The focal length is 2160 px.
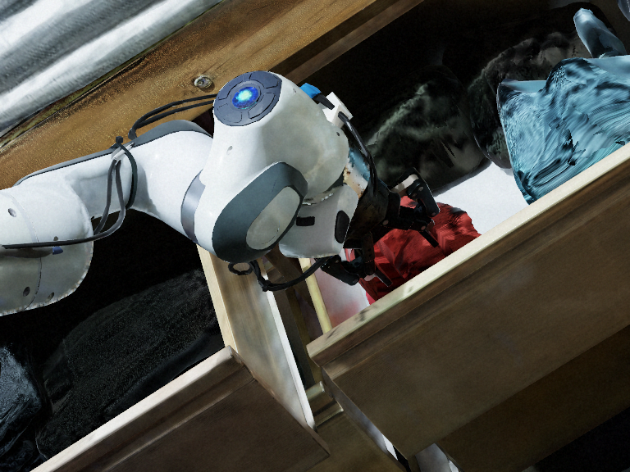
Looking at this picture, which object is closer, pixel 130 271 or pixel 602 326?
pixel 602 326

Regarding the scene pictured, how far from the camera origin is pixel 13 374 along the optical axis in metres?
2.56

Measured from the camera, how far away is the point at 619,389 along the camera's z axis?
2.52 meters

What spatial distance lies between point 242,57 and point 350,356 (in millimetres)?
366

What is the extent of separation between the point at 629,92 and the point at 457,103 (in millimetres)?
240

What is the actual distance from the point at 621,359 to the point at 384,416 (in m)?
0.35

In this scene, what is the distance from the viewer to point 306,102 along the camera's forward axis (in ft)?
6.81

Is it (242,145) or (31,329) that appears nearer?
(242,145)

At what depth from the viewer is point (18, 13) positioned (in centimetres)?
228.8

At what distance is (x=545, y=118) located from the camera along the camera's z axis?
7.631 ft

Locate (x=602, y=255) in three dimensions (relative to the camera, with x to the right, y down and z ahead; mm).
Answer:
(292, 20, 2202)

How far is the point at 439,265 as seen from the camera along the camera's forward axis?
218.2cm

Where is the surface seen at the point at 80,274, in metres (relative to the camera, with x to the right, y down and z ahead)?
(-0.210, 0.034, 1.942)

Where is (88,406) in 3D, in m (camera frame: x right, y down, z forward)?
(-0.264, 0.199, 2.517)

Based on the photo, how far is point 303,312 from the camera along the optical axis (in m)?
2.72

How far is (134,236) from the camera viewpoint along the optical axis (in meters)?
2.70

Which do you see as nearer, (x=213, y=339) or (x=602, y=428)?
(x=213, y=339)

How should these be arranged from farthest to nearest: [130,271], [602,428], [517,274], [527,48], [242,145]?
1. [602,428]
2. [130,271]
3. [527,48]
4. [517,274]
5. [242,145]

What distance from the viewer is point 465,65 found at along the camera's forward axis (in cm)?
249.5

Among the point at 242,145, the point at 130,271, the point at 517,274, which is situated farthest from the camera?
the point at 130,271

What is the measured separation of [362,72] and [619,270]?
51.1 centimetres

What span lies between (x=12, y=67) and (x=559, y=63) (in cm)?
58.4

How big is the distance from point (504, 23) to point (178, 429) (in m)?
0.64
